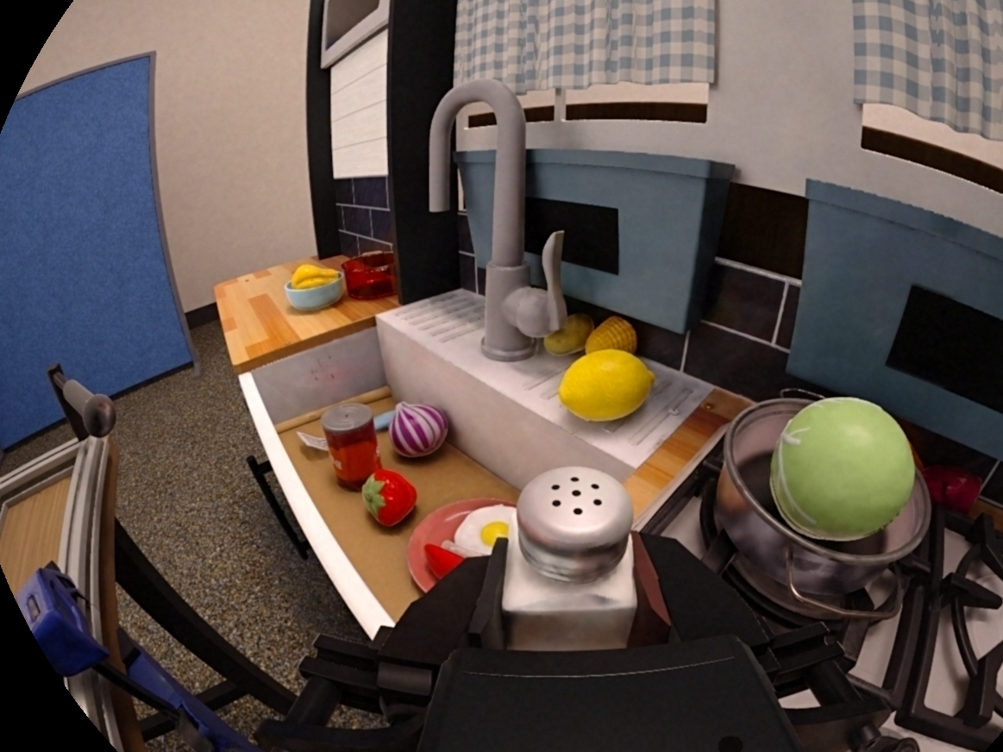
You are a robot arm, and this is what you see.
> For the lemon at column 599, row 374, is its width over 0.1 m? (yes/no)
No.
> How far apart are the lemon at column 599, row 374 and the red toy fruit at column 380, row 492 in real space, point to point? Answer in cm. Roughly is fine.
~17 cm
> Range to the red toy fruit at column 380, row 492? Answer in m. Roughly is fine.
0.26 m.
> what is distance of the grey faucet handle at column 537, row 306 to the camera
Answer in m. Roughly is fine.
Depth: 0.29 m.
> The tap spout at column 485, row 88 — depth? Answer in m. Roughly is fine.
It's 0.26 m away.
